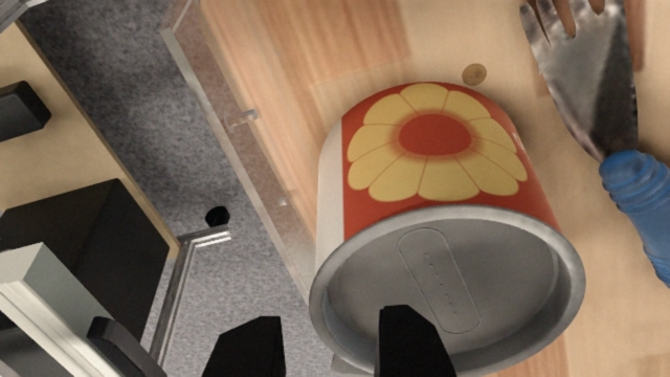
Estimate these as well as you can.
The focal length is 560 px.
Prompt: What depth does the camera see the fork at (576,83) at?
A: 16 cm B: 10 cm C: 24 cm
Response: A

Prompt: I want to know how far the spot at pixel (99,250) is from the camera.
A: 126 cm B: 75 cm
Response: B

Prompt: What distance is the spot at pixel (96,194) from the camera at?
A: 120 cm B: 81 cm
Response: B

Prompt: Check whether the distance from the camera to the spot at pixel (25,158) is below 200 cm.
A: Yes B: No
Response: A

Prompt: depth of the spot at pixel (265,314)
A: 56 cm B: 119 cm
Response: B

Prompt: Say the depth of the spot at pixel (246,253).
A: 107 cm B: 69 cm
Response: A

